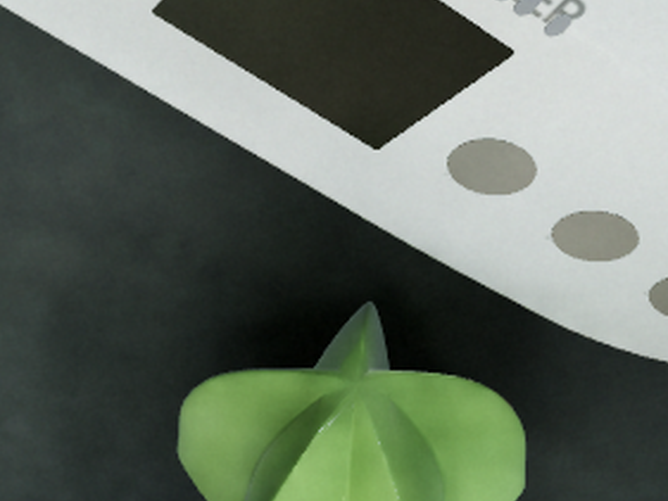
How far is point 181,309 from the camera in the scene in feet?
0.65

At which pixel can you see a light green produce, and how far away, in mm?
(298, 497), 156 mm

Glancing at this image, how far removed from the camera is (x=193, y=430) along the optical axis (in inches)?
7.10

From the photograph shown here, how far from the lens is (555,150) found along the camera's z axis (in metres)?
0.14

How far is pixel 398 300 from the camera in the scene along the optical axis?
196 mm

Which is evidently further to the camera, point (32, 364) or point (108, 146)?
point (32, 364)

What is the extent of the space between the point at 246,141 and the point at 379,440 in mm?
35

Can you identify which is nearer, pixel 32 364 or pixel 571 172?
pixel 571 172

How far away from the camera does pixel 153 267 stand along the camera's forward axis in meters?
0.19

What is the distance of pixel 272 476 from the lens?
0.16 metres

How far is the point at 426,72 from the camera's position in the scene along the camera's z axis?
135 mm

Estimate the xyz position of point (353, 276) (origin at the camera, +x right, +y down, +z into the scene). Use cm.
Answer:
(0.3, 0.4, 19.3)

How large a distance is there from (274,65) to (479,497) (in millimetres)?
70

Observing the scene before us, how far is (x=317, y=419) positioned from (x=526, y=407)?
0.07 meters

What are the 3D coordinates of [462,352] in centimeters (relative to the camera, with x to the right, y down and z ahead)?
(1.8, 1.5, 20.3)

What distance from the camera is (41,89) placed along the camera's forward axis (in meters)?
0.17
